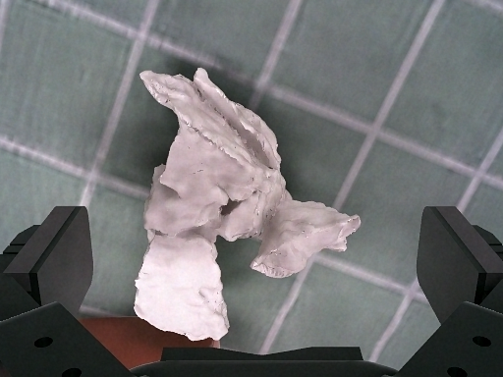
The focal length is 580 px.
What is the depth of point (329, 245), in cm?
16.1
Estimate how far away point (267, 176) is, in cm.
16.4
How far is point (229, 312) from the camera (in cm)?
20.9
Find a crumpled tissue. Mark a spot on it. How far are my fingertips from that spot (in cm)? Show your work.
Where the fingertips would meet: at (255, 230), depth ~ 15.7 cm
Crumpled tissue: at (177, 293), depth ~ 16.9 cm
Forward = object depth - fingertip depth = 16.9 - 15.7 = 1.2 cm
Right of the fingertips ~ -2.2 cm
Down from the fingertips ~ 1.9 cm
Total distance = sqrt(forward**2 + right**2 + down**2) = sqrt(1.2**2 + (-2.2)**2 + 1.9**2) = 3.1 cm
